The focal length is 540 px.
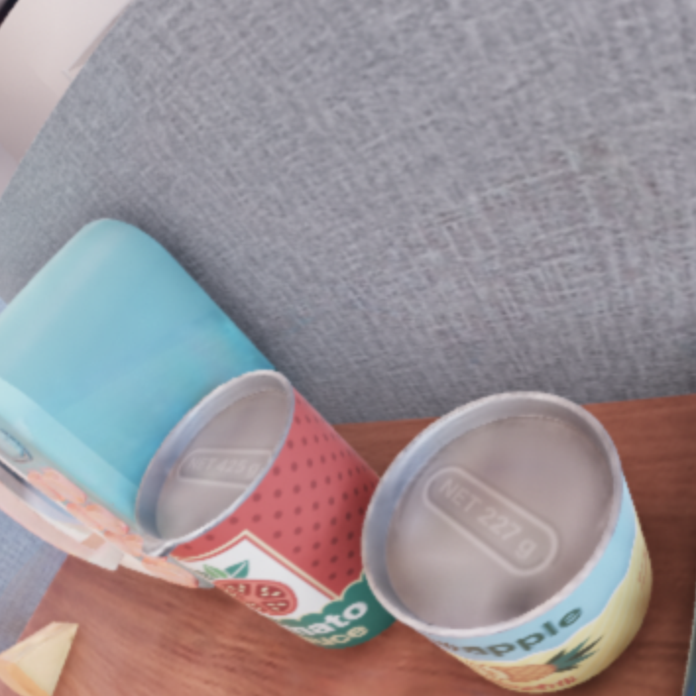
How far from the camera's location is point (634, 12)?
9.6cm

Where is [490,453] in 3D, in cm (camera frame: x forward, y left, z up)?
(13.6, -3.8, -2.7)

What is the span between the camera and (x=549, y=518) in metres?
0.11

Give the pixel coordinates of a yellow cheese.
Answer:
[44, 647]

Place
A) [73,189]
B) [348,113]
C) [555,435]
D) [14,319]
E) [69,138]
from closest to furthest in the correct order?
[555,435] → [348,113] → [14,319] → [69,138] → [73,189]

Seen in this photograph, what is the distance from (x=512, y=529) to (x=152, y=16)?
0.18 meters

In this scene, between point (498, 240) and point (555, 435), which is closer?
point (555, 435)

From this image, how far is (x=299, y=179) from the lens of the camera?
175 mm

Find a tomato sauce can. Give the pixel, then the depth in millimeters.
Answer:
(290, 543), 138 millimeters

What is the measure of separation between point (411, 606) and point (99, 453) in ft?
0.40

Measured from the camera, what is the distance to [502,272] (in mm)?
171

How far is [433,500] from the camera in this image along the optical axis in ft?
0.44

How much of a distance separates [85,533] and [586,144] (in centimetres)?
31.6

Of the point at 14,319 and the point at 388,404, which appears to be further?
the point at 388,404

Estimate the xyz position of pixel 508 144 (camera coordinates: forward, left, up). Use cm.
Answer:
(13.7, -4.4, 5.6)

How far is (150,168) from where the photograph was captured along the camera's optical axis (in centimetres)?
19.5

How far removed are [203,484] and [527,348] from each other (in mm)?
124

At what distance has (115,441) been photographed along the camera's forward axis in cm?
18.0

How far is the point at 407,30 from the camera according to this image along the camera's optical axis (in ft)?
0.40
